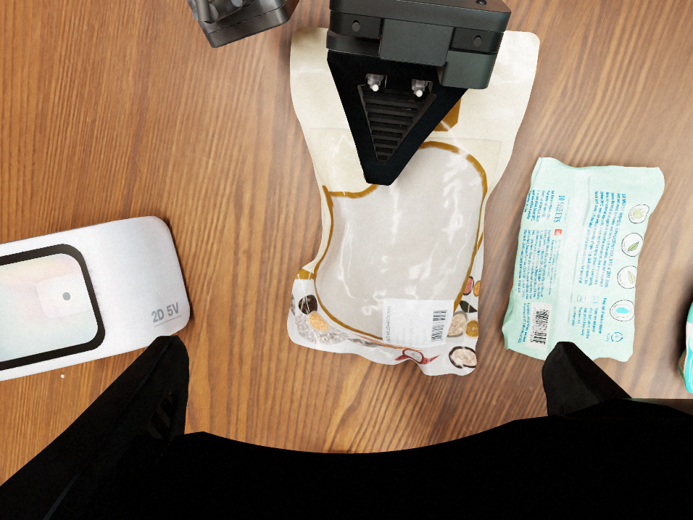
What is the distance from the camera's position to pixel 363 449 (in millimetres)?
340

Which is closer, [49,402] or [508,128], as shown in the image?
[508,128]

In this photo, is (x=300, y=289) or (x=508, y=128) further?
(x=300, y=289)

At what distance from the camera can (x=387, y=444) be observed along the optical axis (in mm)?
335

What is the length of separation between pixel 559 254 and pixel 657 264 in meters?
0.063

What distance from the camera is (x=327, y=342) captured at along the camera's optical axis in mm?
308

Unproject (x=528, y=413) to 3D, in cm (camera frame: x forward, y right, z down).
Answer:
(30.7, 12.7, 10.7)

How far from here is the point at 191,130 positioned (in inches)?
12.72

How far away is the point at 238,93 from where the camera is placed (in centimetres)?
31.0

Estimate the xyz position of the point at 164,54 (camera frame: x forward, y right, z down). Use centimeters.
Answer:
(31.7, -13.0, -14.8)

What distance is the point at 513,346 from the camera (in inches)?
11.56

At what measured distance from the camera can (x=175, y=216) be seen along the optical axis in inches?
13.34

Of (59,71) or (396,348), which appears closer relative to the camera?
(396,348)

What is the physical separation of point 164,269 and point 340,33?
229mm

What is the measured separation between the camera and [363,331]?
0.283m

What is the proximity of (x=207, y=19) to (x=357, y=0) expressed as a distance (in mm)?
57

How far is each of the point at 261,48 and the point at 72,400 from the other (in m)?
0.340

